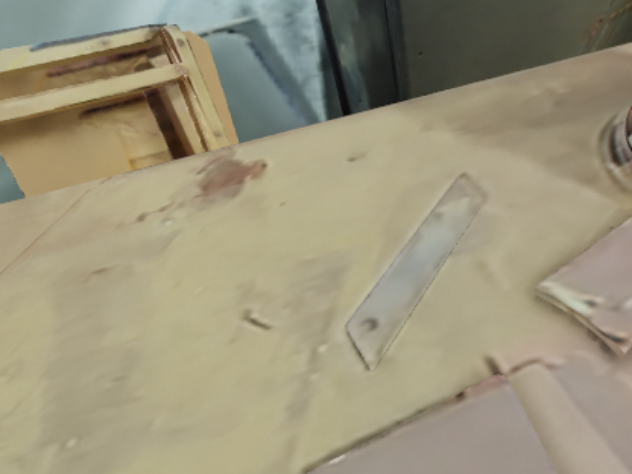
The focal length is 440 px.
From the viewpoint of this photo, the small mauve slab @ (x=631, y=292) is 0.16 m away.
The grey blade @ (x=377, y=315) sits 0.18 m from the camera.
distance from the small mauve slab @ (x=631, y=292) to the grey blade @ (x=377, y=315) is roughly 0.10 m
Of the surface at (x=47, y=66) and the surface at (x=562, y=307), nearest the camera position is the surface at (x=562, y=307).
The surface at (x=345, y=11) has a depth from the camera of 0.85 m.
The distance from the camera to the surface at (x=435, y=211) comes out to 0.21 m.
